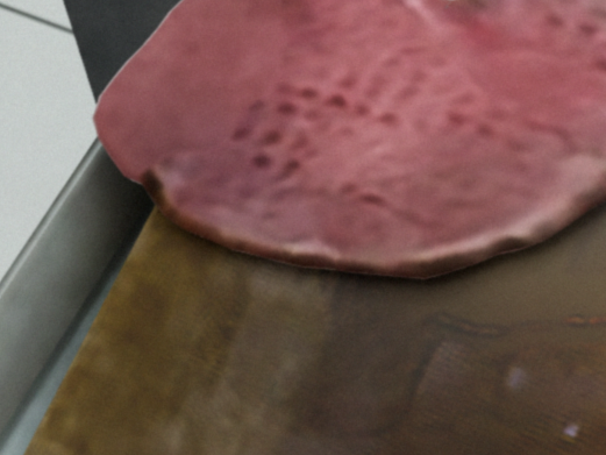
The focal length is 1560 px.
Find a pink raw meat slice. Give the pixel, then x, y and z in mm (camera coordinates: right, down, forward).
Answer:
(460, 157), at (45, -20, 444)

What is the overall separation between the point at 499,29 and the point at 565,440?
130 mm

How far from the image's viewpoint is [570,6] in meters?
0.469

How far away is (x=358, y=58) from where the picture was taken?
46.4cm

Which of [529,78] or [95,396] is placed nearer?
[95,396]

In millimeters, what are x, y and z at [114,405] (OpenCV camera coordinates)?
(-51, 48, 418)

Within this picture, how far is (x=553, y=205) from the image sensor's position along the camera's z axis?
433 mm

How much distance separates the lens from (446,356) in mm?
419

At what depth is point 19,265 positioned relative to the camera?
0.459m

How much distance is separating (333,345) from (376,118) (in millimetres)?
71

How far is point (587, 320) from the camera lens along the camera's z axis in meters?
0.421

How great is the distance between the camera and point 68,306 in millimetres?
462

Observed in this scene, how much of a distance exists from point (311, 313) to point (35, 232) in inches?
3.65

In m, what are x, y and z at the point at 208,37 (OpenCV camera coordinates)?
(-0.029, -0.058, 0.473)

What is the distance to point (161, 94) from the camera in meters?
0.463

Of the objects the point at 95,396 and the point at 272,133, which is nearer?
the point at 95,396

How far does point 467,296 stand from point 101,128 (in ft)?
0.391
